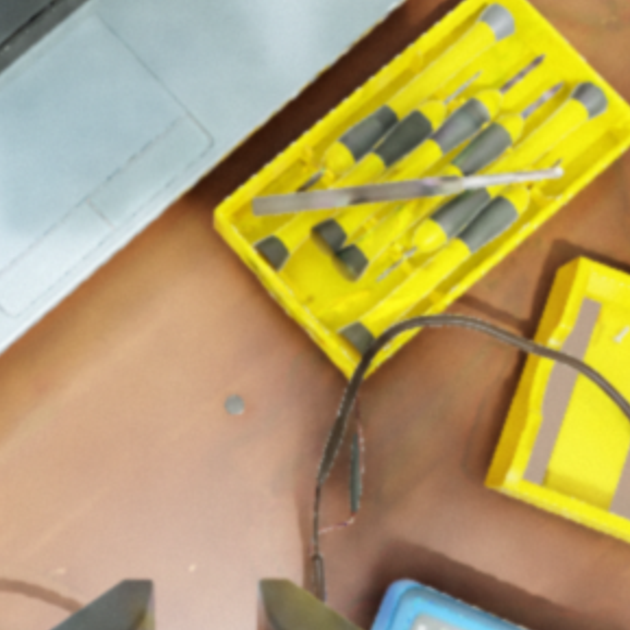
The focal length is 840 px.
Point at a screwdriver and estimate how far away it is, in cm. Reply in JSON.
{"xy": [402, 219], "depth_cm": 29.1}
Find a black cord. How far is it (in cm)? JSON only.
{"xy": [332, 447], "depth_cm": 26.7}
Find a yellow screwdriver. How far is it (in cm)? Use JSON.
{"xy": [456, 134], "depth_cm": 29.4}
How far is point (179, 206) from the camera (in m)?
0.306
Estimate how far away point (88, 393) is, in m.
0.296
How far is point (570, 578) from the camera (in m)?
0.289
